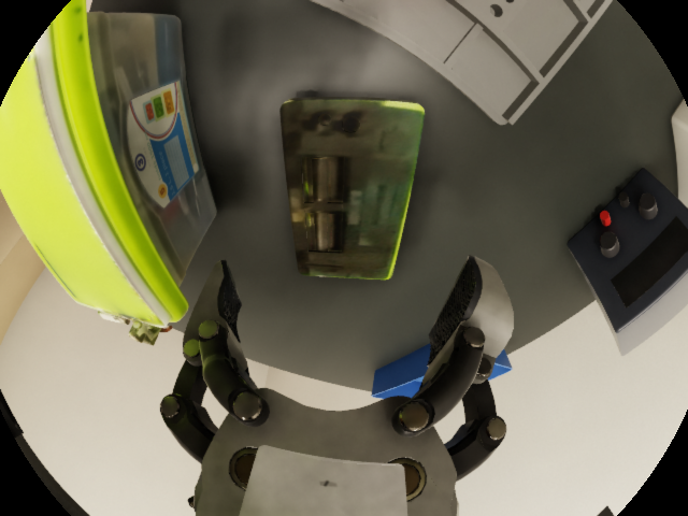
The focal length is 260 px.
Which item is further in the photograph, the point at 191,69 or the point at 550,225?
the point at 550,225

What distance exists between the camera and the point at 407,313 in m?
0.275

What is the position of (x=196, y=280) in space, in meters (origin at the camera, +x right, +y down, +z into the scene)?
(-0.165, 0.025, 0.256)

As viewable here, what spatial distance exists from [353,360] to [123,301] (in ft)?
1.082

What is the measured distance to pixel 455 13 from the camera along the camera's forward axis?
8.4 cm

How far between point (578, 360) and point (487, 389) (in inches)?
16.20

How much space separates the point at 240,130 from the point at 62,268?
0.476 feet

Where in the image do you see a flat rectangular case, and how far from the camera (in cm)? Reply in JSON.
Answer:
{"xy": [333, 194], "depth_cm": 16.2}

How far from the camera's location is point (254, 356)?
1.288ft

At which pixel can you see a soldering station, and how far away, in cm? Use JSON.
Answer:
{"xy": [617, 262], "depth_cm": 13.0}

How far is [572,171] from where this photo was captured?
0.457 feet

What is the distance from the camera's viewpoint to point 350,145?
0.137m

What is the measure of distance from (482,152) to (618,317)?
0.172 metres

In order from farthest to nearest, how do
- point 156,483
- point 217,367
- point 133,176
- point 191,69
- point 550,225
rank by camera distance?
point 156,483, point 550,225, point 191,69, point 133,176, point 217,367

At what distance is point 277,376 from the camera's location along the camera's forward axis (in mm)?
1582

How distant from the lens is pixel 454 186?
16.5 centimetres

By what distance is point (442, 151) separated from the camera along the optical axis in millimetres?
148

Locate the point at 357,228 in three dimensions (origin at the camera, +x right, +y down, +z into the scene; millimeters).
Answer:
(9, -20, 179)

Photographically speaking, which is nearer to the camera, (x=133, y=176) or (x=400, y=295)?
(x=133, y=176)
